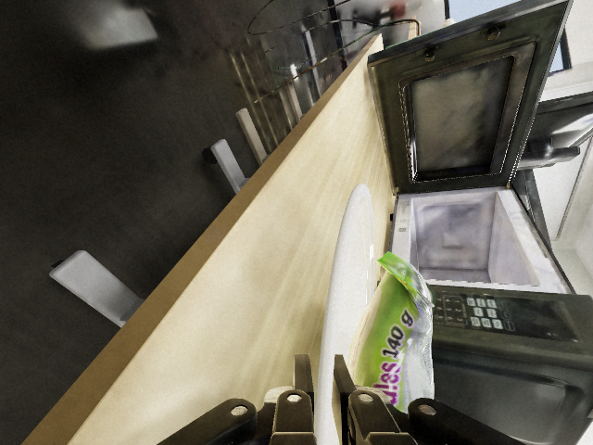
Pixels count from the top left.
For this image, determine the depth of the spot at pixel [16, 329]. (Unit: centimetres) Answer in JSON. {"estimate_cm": 51.0}
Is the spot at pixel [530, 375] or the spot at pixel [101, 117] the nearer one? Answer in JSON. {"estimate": "spot at pixel [530, 375]"}
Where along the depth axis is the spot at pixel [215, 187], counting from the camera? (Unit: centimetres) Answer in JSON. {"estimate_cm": 101.2}
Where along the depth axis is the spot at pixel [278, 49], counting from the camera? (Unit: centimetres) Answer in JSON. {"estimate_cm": 150.7}
